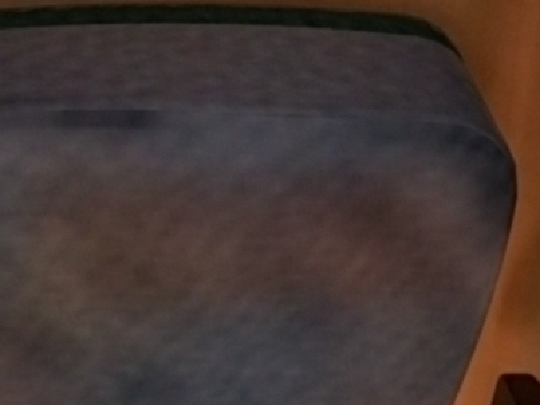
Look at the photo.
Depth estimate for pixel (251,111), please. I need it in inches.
Roughly 2.9 inches.
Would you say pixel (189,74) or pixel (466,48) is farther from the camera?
Pixel (466,48).
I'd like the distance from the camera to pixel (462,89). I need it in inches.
Roughly 3.2 inches.
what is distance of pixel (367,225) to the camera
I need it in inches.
Roughly 3.2 inches.
